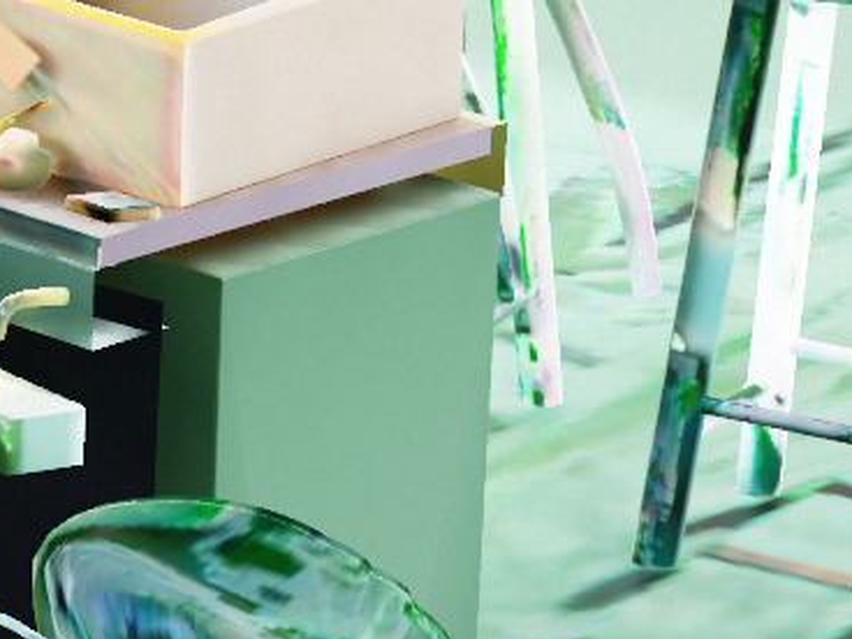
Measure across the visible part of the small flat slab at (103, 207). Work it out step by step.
True size ≈ 3.7 cm
Opposite edges: (72, 212), (150, 202)
Size in the image = sqrt((150 - 72)^2 + (212 - 202)^2) = 79 px
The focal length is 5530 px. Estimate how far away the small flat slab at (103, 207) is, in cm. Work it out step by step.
Depth = focal length * true size / size in the image = 5530 * 3.7 / 79 = 259.0 cm
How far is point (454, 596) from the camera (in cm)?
285.6
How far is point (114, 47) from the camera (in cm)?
262.9
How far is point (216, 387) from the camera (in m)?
2.675
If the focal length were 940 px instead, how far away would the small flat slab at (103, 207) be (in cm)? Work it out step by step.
Depth = focal length * true size / size in the image = 940 * 3.7 / 79 = 44.0 cm
